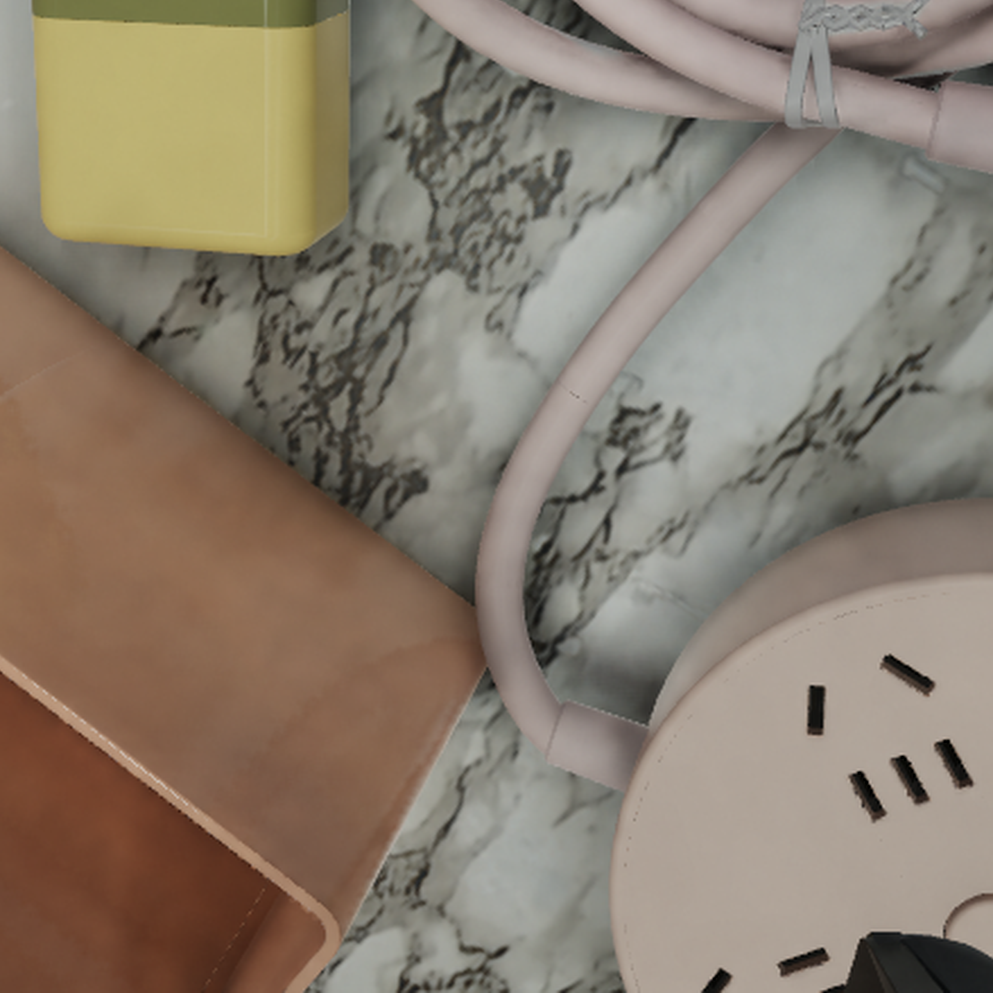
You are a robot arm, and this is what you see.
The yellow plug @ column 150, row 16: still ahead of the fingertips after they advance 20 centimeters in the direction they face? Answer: No.
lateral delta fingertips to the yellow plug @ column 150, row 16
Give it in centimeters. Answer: Seen from the wrist camera, the yellow plug @ column 150, row 16 is offset from the fingertips by 3.0 centimeters left.
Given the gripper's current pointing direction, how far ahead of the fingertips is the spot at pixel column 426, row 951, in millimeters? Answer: Ignoring sideways offset, the spot at pixel column 426, row 951 is ahead of the fingertips along the tool axis by 117 millimeters.
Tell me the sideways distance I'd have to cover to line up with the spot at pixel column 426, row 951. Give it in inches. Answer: The TCP must translate sideways to align with the spot at pixel column 426, row 951, by 0.4 inches right.
